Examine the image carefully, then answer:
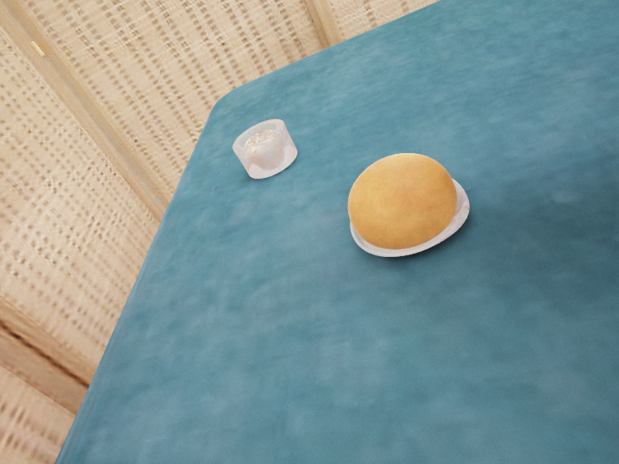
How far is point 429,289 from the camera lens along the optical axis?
11.11 inches

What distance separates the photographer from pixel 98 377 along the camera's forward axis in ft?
1.14

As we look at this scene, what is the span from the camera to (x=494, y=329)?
24.5cm

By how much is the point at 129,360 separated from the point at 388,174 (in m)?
0.24

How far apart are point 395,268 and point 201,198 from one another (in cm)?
27.2

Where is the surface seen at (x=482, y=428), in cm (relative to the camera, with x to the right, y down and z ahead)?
(8.0, 9.1, 21.0)

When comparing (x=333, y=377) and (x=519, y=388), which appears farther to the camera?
(x=333, y=377)

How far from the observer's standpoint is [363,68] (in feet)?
1.94

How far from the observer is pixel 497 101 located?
40.7 centimetres

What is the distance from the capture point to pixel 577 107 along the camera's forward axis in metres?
0.35

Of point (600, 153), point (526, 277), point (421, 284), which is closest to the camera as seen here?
point (526, 277)

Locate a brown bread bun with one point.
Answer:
(396,215)

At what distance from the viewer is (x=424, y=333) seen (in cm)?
26.0

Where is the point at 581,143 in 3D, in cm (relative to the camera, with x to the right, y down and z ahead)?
(19.4, -6.3, 32.3)

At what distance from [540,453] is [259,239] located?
0.866 ft

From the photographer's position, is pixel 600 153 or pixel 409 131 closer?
pixel 600 153

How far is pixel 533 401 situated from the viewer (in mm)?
210

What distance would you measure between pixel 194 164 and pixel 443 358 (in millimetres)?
430
